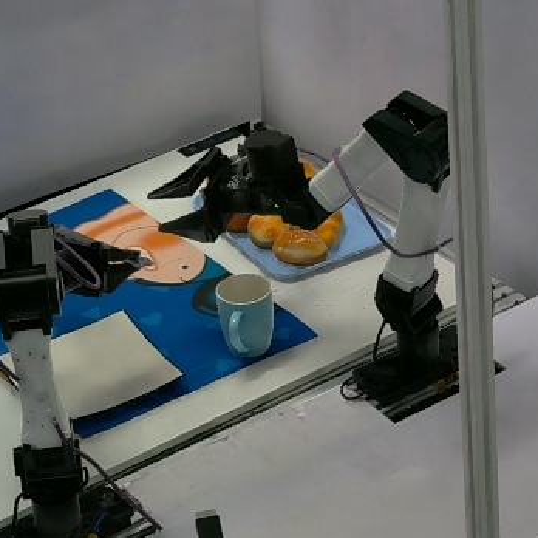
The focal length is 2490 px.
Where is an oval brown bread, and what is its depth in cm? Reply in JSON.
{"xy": [288, 249], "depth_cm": 390.2}
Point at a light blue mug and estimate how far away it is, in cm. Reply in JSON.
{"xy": [255, 305], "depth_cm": 365.0}
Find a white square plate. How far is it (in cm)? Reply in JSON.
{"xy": [130, 371], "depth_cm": 367.7}
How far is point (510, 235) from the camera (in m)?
3.88
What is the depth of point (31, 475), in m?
3.29
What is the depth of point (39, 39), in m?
3.99
